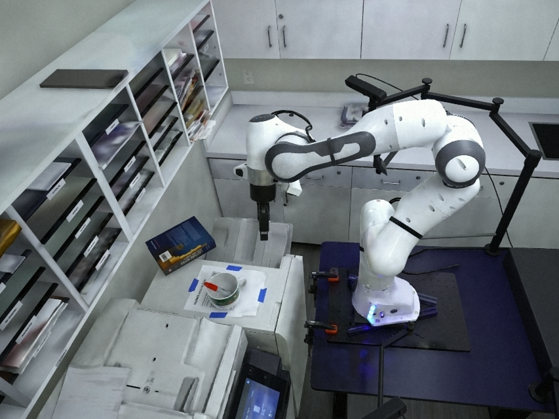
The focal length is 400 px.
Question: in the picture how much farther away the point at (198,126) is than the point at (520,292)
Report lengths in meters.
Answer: about 0.32 m

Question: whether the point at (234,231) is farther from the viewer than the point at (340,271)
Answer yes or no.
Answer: yes

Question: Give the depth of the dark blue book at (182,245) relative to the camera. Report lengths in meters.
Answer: about 1.70 m

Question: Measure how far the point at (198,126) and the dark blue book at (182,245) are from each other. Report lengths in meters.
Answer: about 0.50 m

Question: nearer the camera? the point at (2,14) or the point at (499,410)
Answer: the point at (2,14)

